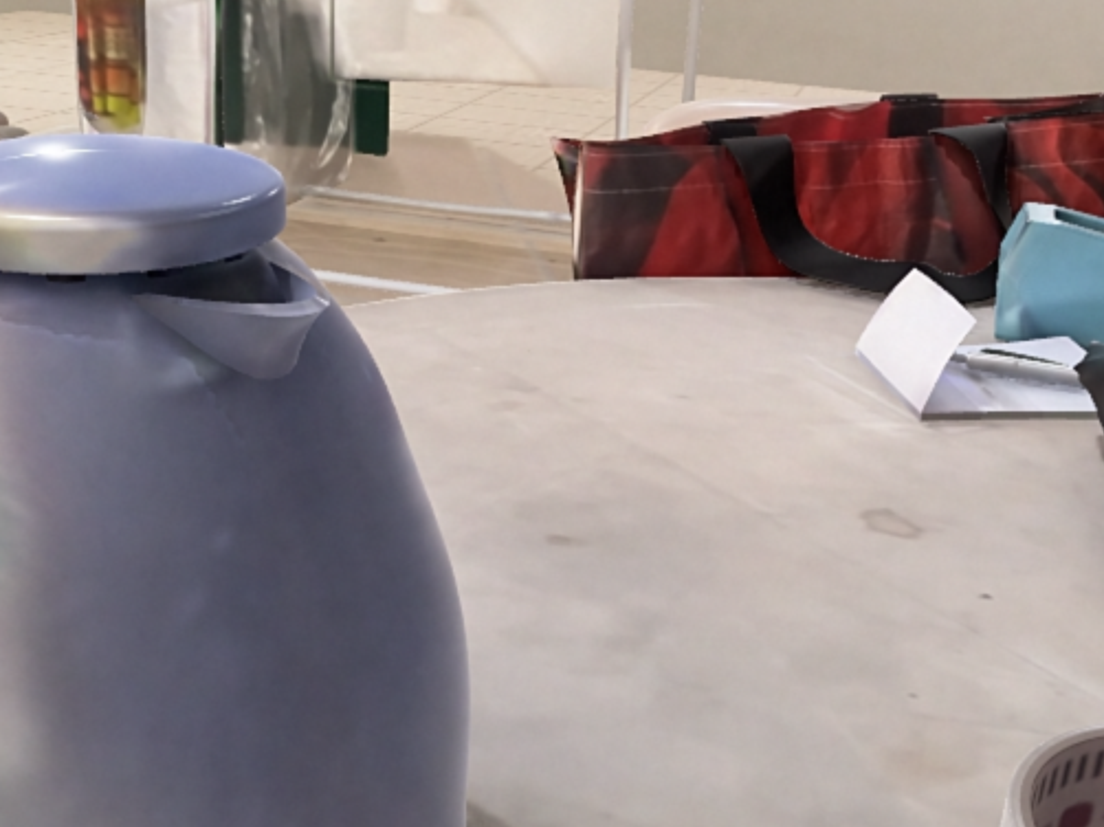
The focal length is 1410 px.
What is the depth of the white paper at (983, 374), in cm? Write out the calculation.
Actual size ≈ 11.1 cm
Edges: (869, 323), (1084, 420)
Size in pixels = √((1084 − 869)² + (420 − 323)²) = 236 px
Distance = focal length × actual size ÷ size in pixels = 1410 × 11.1 ÷ 236 = 66.3 cm
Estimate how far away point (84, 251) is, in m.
0.227
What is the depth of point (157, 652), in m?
0.224
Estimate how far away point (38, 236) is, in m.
0.225
